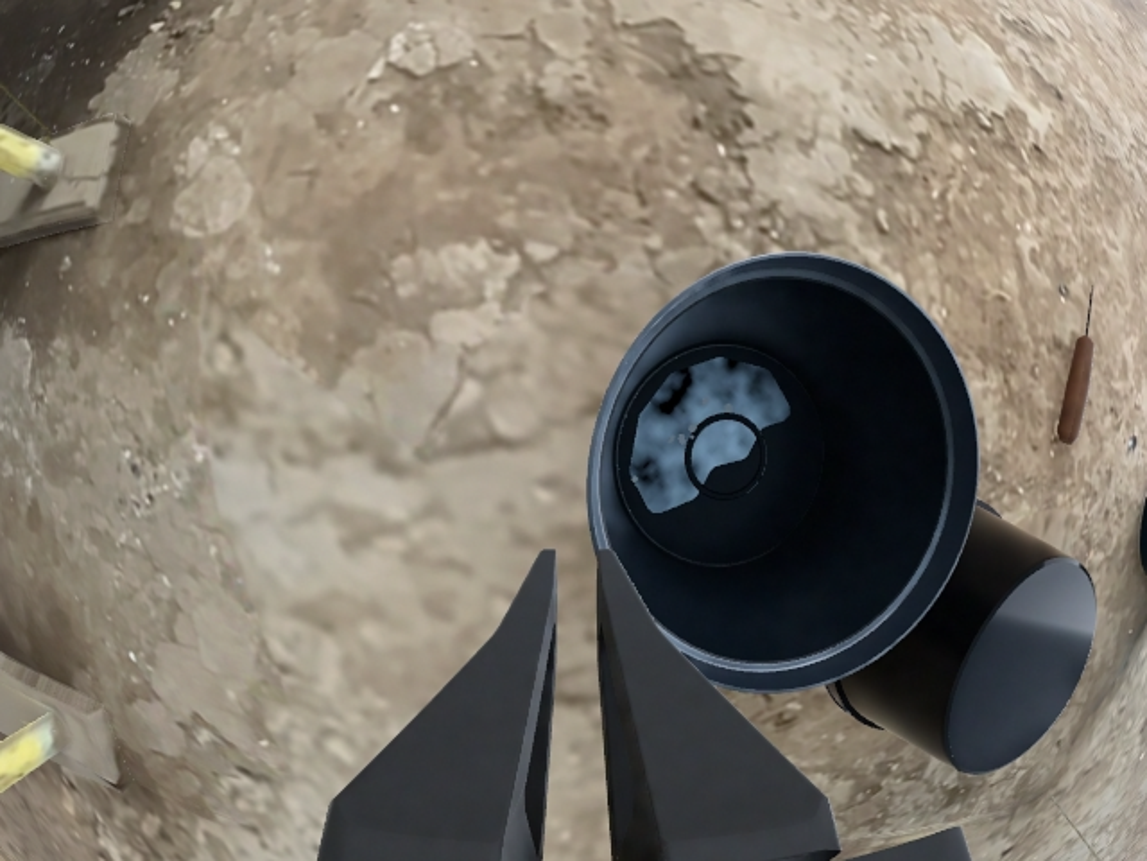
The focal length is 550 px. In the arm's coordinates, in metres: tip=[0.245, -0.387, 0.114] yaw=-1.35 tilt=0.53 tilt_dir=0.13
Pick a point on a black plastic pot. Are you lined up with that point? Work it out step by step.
Black plastic pot: at (773, 499)
Spot straight below the gripper: (559, 483)
Error right in the picture ≈ 0.104 m
Error up in the picture ≈ -0.009 m
Picture right, in the arm's axes = (cos(yaw), sin(yaw)) = (cos(-1.35), sin(-1.35)) = (0.219, -0.976)
Picture up, in the arm's axes = (-sin(yaw), cos(yaw)) = (0.976, 0.219)
Move = error right * picture right + error up * picture up = 0.104 * (0.219, -0.976) + (-0.009) * (0.976, 0.219) = (0.014, -0.103) m
Goal = tip + move = (0.245, -0.387) + (0.014, -0.103) = (0.259, -0.490) m
Length of the move = sqrt(0.014^2 + (-0.103)^2) = 0.104 m
Lined up (within 0.02 m)? 0.104 >= 0.02, so no
